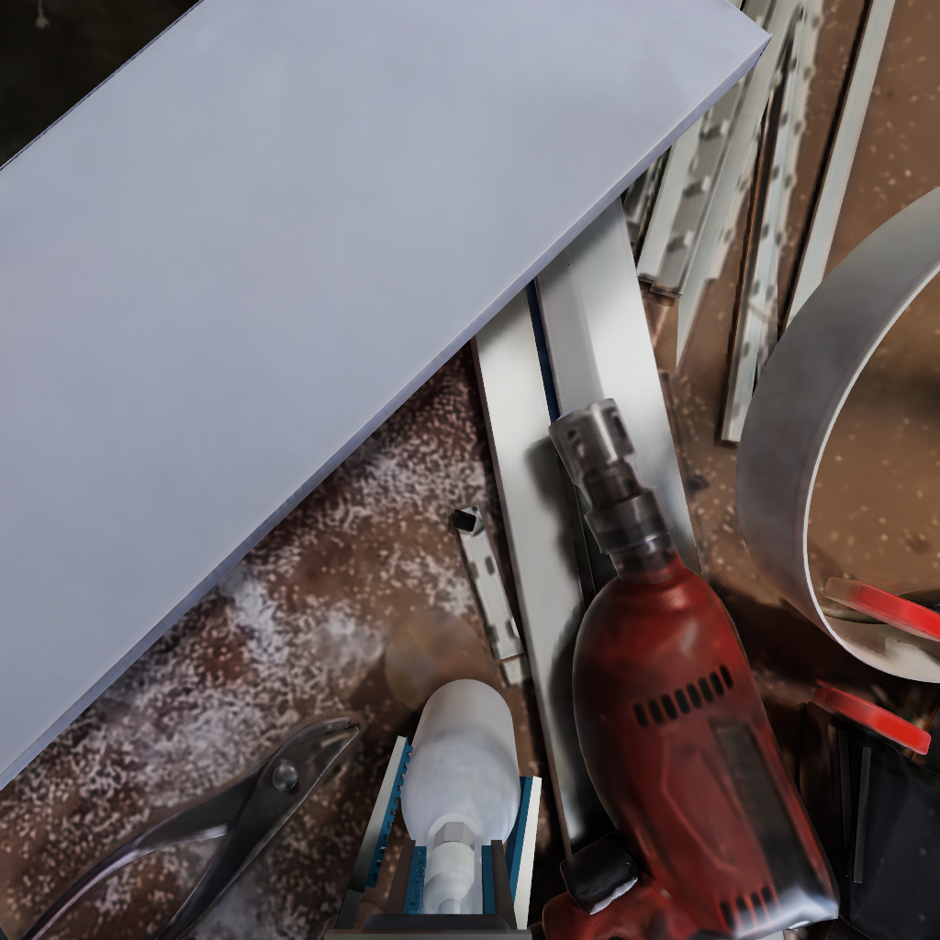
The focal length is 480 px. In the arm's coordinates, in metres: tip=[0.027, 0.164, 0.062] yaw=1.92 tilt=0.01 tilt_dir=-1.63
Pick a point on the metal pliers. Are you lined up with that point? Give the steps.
Metal pliers: pixel (278, 795)
Where the gripper would land: (454, 841)
Offset right in the picture ≈ -0.095 m
Offset up in the picture ≈ -0.029 m (measured parallel to the ground, though from here the point appears above the landing spot)
Picture right, in the arm's axes = (cos(yaw), sin(yaw)) = (cos(1.92), sin(1.92)) = (-0.342, 0.940)
Picture up, in the arm's axes = (-sin(yaw), cos(yaw)) = (-0.940, -0.342)
Move = offset right × picture right + offset up × picture up = -0.095 × (-0.342, 0.940) + (-0.029) × (-0.940, -0.342) = (0.060, -0.079) m
Target = tip + move = (0.027, 0.164) + (0.060, -0.079) = (0.087, 0.085) m
Distance to move = √(0.060² + (-0.079)²) = 0.099 m
Lined up (within 0.02 m)? 0.099 ≥ 0.02, so no
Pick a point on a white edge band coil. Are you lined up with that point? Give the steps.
White edge band coil: pixel (765, 482)
Where the gripper would land: (454, 841)
Offset right in the picture ≈ 0.131 m
Offset up in the picture ≈ 0.127 m
Picture right, in the arm's axes = (cos(yaw), sin(yaw)) = (cos(1.92), sin(1.92)) = (-0.342, 0.940)
Picture up, in the arm's axes = (-sin(yaw), cos(yaw)) = (-0.940, -0.342)
Move = offset right × picture right + offset up × picture up = 0.131 × (-0.342, 0.940) + 0.127 × (-0.940, -0.342) = (-0.164, 0.080) m
Target = tip + move = (0.027, 0.164) + (-0.164, 0.080) = (-0.137, 0.244) m
Distance to move = √((-0.164)² + 0.080²) = 0.182 m
Lined up (within 0.02 m)? 0.182 ≥ 0.02, so no
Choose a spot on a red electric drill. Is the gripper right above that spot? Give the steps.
Red electric drill: pixel (705, 807)
Where the gripper would land: (454, 841)
Offset right in the picture ≈ 0.099 m
Offset up in the picture ≈ -0.003 m
Picture right, in the arm's axes = (cos(yaw), sin(yaw)) = (cos(1.92), sin(1.92)) = (-0.342, 0.940)
Picture up, in the arm's axes = (-sin(yaw), cos(yaw)) = (-0.940, -0.342)
Move = offset right × picture right + offset up × picture up = 0.099 × (-0.342, 0.940) + (-0.003) × (-0.940, -0.342) = (-0.031, 0.094) m
Target = tip + move = (0.027, 0.164) + (-0.031, 0.094) = (-0.004, 0.258) m
Distance to move = √((-0.031)² + 0.094²) = 0.099 m
Lined up (within 0.02 m)? 0.099 ≥ 0.02, so no
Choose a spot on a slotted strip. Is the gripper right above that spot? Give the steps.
Slotted strip: pixel (655, 240)
Where the gripper would land: (454, 841)
Offset right in the picture ≈ 0.117 m
Offset up in the picture ≈ 0.280 m
Picture right, in the arm's axes = (cos(yaw), sin(yaw)) = (cos(1.92), sin(1.92)) = (-0.342, 0.940)
Picture up, in the arm's axes = (-sin(yaw), cos(yaw)) = (-0.940, -0.342)
Move = offset right × picture right + offset up × picture up = 0.117 × (-0.342, 0.940) + 0.280 × (-0.940, -0.342) = (-0.303, 0.014) m
Target = tip + move = (0.027, 0.164) + (-0.303, 0.014) = (-0.276, 0.178) m
Distance to move = √((-0.303)² + 0.014²) = 0.303 m
Lined up (within 0.02 m)? 0.303 ≥ 0.02, so no
